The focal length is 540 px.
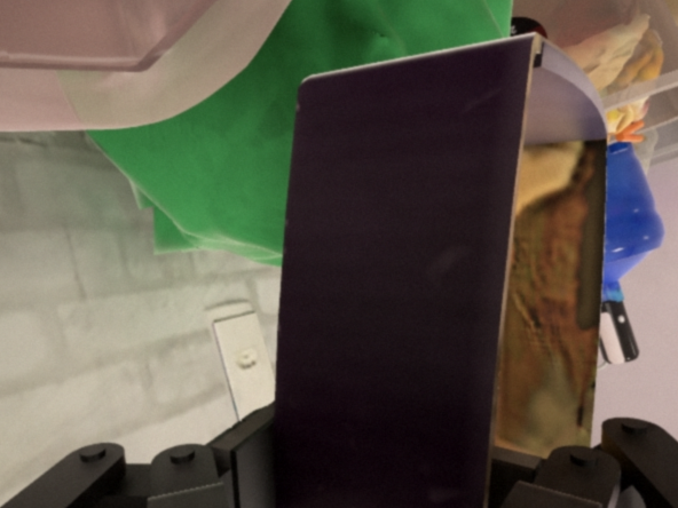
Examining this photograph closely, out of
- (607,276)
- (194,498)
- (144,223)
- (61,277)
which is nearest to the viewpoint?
(194,498)

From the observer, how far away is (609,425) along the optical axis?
115mm

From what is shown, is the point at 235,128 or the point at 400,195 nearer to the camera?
the point at 400,195

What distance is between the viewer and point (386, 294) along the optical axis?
4.12 inches

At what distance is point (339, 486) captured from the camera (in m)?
0.11

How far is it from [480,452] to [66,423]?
390mm

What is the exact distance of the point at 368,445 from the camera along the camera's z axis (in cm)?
10.8

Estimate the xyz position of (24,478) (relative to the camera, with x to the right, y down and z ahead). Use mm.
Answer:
(-211, 151, 362)

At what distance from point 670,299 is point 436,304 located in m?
1.96

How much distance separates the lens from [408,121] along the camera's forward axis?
104 mm

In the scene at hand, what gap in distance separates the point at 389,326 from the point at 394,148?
1.35 inches

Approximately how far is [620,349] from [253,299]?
81.8 cm

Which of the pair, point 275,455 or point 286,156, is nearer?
point 275,455

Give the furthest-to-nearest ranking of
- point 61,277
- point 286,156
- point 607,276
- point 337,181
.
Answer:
point 607,276 > point 61,277 > point 286,156 > point 337,181

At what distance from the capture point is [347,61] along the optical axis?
1.242 ft

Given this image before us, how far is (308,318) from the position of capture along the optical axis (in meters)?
0.12

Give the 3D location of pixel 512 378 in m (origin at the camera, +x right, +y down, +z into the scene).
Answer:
(0.097, 0.069, 0.305)

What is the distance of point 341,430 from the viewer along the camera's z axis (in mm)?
112

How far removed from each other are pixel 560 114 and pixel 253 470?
15.7 centimetres

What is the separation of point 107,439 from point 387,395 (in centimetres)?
38.9

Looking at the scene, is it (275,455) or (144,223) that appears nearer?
(275,455)

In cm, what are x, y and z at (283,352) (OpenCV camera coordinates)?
(-1.2, 2.2, 12.1)

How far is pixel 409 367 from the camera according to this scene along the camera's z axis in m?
0.10
